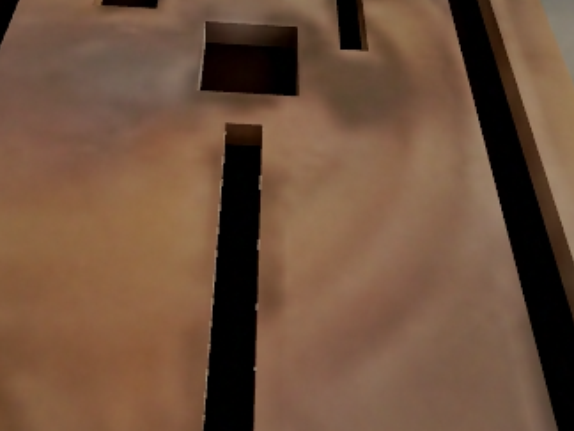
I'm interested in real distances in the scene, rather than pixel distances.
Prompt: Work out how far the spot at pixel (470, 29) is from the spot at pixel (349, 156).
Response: ~32mm

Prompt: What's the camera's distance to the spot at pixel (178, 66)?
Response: ~85mm

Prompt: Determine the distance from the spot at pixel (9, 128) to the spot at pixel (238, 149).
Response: ~22mm

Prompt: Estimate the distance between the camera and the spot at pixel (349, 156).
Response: ~77mm

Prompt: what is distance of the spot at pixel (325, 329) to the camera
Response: ~64mm

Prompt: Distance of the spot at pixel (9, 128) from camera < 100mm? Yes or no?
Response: yes

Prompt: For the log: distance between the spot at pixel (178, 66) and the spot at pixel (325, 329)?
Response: ~35mm

